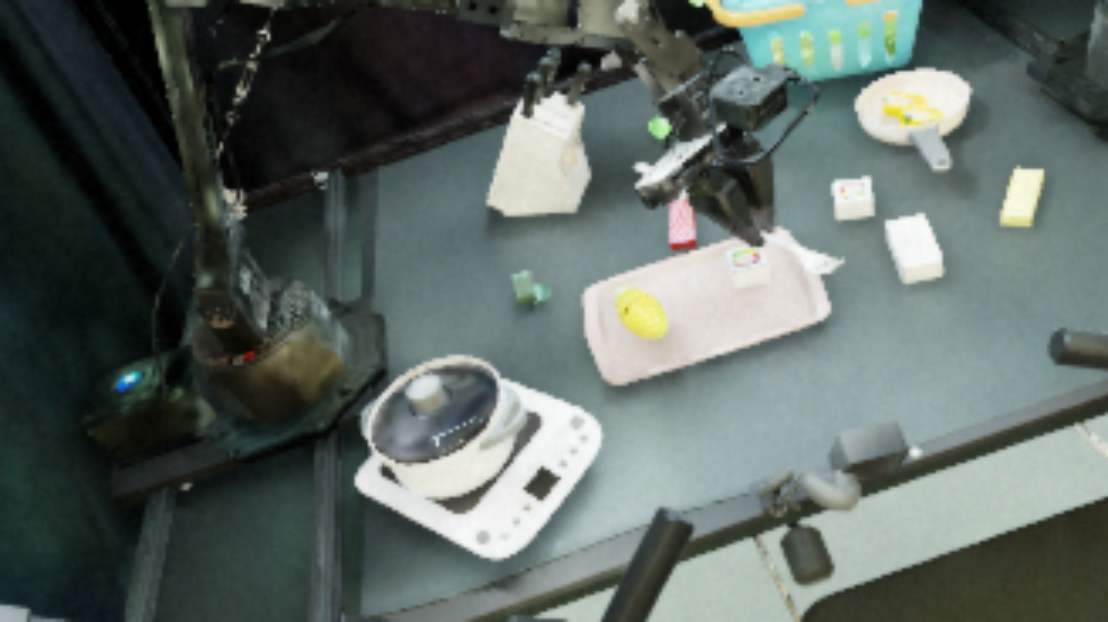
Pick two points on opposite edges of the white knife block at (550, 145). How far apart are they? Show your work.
Real size ≈ 13.4 cm
Edges: (531, 212), (563, 100)
Size in pixels = √((563 - 531)² + (212 - 100)²) = 116 px
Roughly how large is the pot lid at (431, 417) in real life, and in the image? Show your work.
Real size ≈ 10.7 cm
Edges: (390, 459), (482, 367)
Size in pixels = √((482 - 390)² + (459 - 367)²) = 130 px
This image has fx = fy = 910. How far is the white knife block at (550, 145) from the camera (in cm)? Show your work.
Distance = focal length × real size / size in pixels = 910 × 13.4 / 116 = 105.1 cm
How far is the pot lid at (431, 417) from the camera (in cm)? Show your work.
Distance = focal length × real size / size in pixels = 910 × 10.7 / 130 = 74.9 cm
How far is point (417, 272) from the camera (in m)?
1.062
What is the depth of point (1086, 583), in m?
0.831
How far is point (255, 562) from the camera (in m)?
0.804
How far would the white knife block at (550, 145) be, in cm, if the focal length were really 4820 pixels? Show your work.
Distance = focal length × real size / size in pixels = 4820 × 13.4 / 116 = 556.8 cm
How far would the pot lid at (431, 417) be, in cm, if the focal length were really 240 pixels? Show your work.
Distance = focal length × real size / size in pixels = 240 × 10.7 / 130 = 19.8 cm
